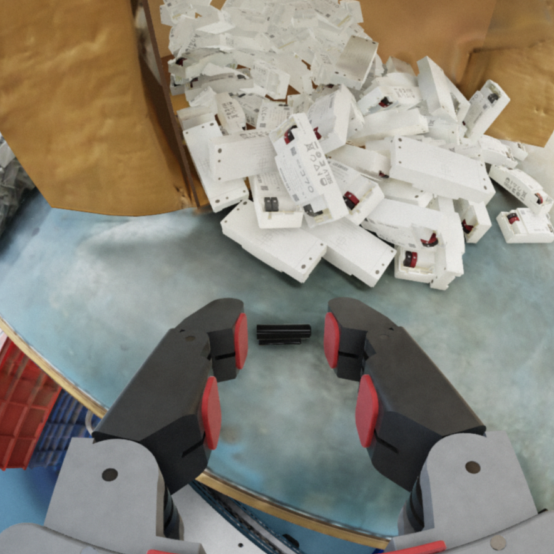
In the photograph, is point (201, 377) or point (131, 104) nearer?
point (201, 377)

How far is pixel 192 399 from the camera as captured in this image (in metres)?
0.122

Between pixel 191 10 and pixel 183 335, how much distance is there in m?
0.478

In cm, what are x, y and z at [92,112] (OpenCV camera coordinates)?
(-14.2, -12.6, 19.2)

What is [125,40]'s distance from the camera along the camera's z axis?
0.489 ft

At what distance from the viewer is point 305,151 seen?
9.08 inches

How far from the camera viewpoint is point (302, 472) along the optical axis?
0.211 m

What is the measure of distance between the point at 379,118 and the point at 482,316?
0.228m

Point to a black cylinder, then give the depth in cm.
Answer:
(275, 330), 24.8 cm

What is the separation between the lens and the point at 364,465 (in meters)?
0.211

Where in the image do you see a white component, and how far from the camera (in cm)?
(418, 230), 23.2 cm

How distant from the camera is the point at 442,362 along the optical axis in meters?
0.246

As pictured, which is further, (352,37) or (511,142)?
(511,142)

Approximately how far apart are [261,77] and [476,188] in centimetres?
31.3

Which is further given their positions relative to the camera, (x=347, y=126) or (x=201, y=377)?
(x=347, y=126)

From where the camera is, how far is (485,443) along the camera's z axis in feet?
0.287

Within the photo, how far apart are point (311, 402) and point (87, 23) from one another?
0.317 m

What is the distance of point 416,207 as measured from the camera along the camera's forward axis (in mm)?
235

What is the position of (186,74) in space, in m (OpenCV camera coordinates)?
(-0.115, -0.257, 0.334)
